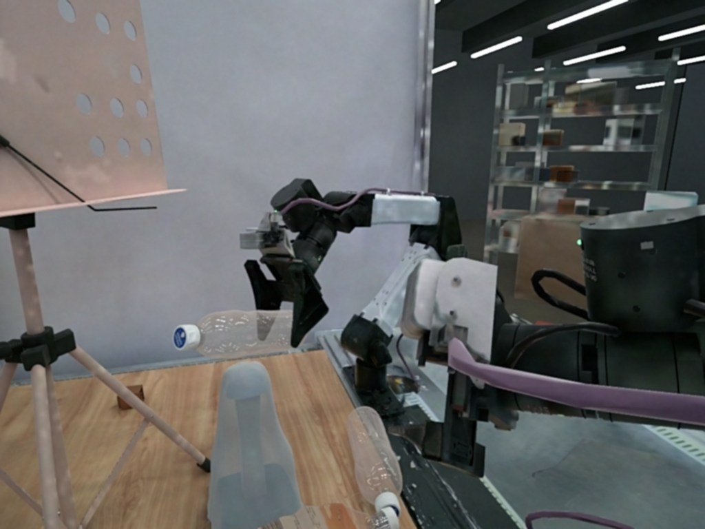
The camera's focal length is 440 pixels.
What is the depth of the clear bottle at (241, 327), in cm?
57.4
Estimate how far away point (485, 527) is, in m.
0.564
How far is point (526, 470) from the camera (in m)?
0.667
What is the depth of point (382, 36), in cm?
107.0
